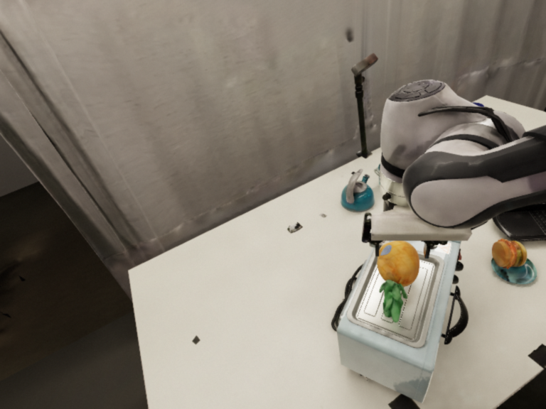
Prompt: Distance, the light blue breakfast station seen at column 373, row 363 to the teal kettle seen at column 362, row 204? Measure in cm.
Response: 59.0 centimetres.

Prompt: how far apart the teal plate seen at column 513, row 274 and the toy hamburger seen at column 510, row 250
Measure in cm.
Response: 7.8 centimetres.

Prompt: Which lies at the greater depth: the teal plate seen at column 513, row 274 or the teal kettle seen at column 362, row 204?
Response: The teal kettle.

Prompt: depth from camera for the orange plush pineapple seen at column 397, row 272
Measure in cm.
Response: 64.1 centimetres.

Prompt: Could you estimate how far pixel column 320, row 237 is from the camera? Measure in cm.
Response: 109.3 centimetres.

Prompt: Tell me which of the light blue breakfast station seen at column 373, row 363 and the toy hamburger seen at column 510, row 250 sits nearer to the lens.
Response: The light blue breakfast station.

